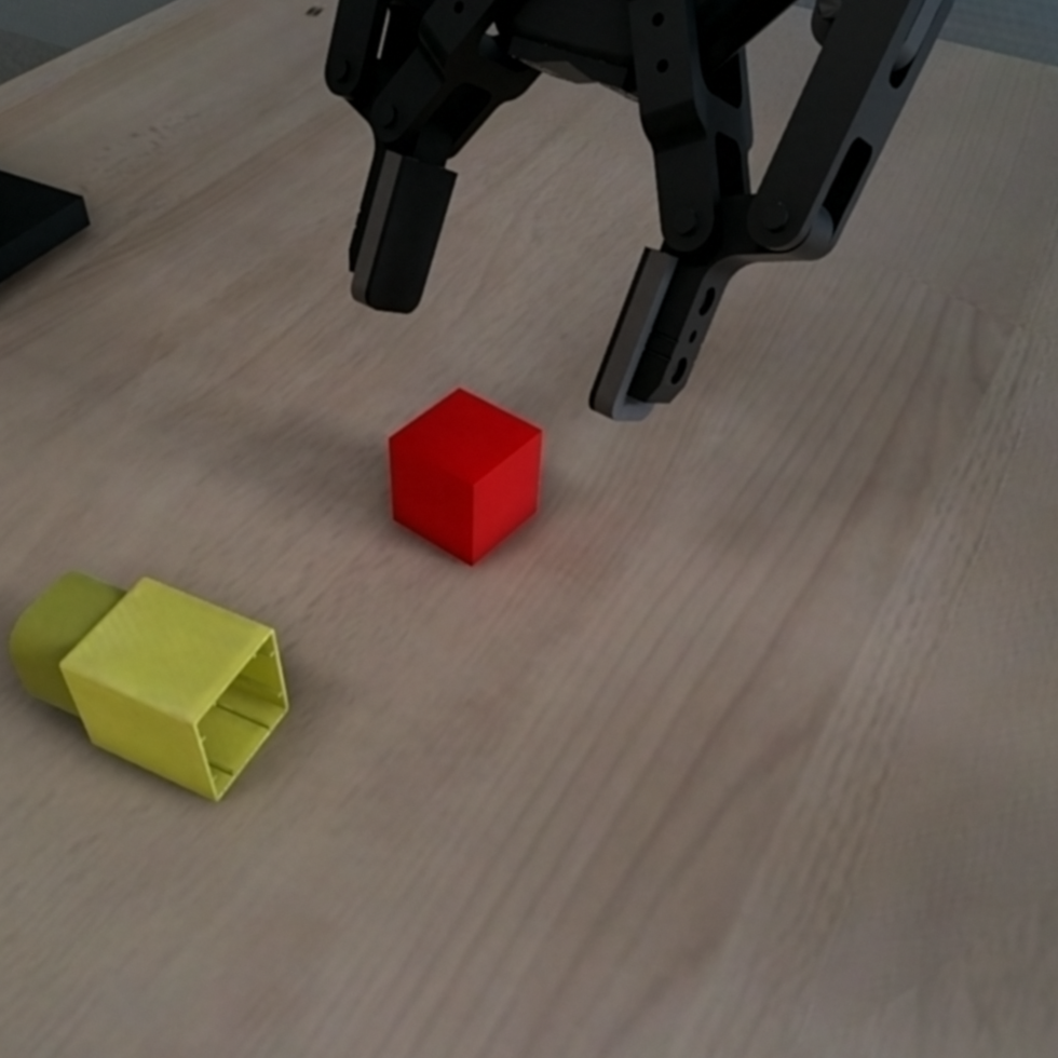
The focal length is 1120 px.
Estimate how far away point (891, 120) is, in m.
0.23
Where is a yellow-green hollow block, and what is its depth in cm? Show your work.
Pixel: (167, 690)
Endpoints: (24, 611), (272, 728)
Apparent size = sqrt((272 - 24)^2 + (728 - 611)^2) = 274 px
True size: about 6.3 cm
Depth = focal length * true size / apparent size = 1120 * 6.3 / 274 = 25.8 cm
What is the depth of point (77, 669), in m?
0.24
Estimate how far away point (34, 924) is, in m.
0.24
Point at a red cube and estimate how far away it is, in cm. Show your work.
Pixel: (448, 469)
Endpoints: (424, 538), (502, 409)
Apparent size = sqrt((502 - 424)^2 + (538 - 409)^2) = 151 px
True size: about 4.2 cm
Depth = focal length * true size / apparent size = 1120 * 4.2 / 151 = 31.2 cm
